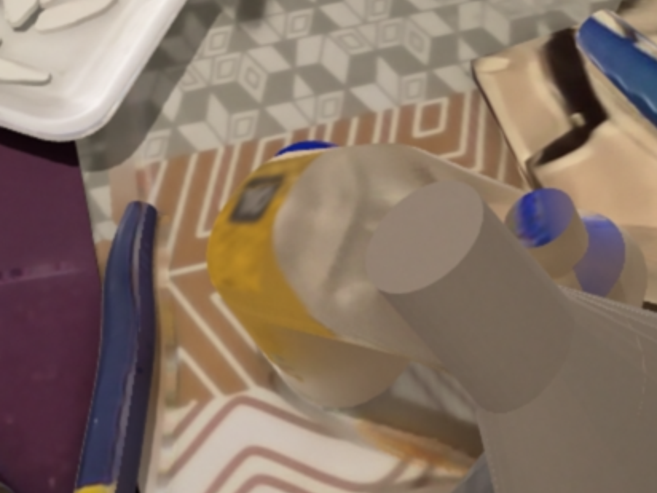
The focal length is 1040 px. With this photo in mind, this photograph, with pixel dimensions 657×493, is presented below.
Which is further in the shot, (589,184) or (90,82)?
(90,82)

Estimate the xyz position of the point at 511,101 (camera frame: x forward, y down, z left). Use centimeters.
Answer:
(45.3, -6.3, -8.0)

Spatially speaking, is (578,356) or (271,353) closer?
(578,356)

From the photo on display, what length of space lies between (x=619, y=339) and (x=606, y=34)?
286 millimetres

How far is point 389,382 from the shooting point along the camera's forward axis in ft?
1.261

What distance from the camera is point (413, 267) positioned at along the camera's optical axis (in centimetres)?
14.8

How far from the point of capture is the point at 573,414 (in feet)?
0.526

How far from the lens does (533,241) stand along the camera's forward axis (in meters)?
0.269

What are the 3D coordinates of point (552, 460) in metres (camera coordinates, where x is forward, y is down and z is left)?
(0.162, 0.033, -0.034)

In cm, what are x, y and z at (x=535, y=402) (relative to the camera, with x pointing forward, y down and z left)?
(15.8, 2.4, -3.1)

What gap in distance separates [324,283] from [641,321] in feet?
0.495

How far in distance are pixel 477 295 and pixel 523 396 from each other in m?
0.021

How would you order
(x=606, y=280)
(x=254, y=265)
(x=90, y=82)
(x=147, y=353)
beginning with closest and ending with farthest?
(x=606, y=280) → (x=254, y=265) → (x=147, y=353) → (x=90, y=82)

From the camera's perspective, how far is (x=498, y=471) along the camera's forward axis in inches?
6.67

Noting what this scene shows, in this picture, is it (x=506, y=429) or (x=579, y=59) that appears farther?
(x=579, y=59)

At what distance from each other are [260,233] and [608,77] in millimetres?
180

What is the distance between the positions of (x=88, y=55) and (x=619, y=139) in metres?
0.239

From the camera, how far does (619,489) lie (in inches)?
6.54

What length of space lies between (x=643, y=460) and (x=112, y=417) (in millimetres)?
238

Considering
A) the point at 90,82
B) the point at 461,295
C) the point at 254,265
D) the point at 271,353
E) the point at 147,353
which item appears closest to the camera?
the point at 461,295

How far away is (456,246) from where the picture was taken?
0.478ft

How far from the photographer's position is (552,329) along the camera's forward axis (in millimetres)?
156

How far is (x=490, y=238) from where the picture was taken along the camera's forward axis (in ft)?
0.481
